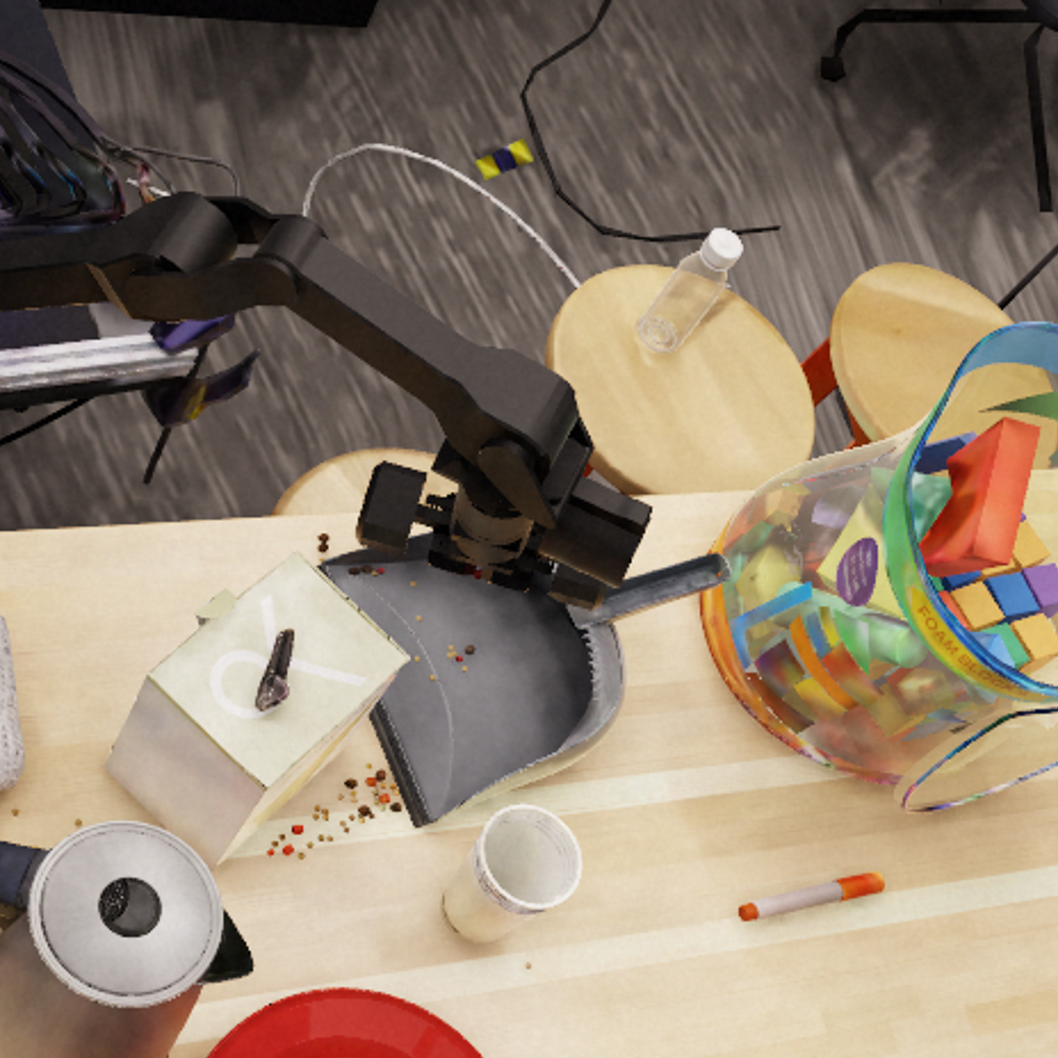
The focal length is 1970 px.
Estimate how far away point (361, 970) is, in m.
1.457
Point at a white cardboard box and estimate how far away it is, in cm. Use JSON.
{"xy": [210, 764], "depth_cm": 135.1}
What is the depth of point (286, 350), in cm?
289.7
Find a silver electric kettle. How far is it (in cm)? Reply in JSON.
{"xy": [128, 970], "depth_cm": 116.5}
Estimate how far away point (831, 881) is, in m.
1.636
